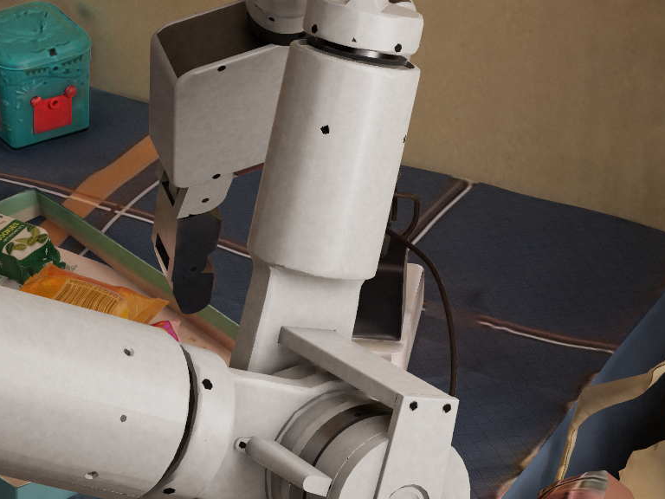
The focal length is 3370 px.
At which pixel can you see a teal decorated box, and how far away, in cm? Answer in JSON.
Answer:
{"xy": [20, 42], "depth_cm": 257.5}

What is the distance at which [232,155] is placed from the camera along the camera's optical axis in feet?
6.693

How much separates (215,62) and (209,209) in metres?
0.163

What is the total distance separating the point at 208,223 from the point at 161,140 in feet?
0.306

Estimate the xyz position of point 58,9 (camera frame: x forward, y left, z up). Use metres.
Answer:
(2.620, 0.213, 0.186)

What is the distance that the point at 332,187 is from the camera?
181.9 centimetres

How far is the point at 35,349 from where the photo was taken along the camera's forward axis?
5.504ft

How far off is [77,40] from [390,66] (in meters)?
0.773

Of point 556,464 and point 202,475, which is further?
point 556,464

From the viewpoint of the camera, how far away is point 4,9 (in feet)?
8.590

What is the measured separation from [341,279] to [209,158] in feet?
0.656

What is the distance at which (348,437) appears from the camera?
1765mm

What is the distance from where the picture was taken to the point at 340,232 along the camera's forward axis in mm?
1825

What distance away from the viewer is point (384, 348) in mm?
2333

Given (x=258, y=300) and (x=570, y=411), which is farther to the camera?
(x=570, y=411)

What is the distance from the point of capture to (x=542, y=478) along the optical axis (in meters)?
2.287

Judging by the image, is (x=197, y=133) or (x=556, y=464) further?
(x=556, y=464)

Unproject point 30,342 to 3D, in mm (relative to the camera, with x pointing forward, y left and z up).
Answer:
(1677, 150, -46)
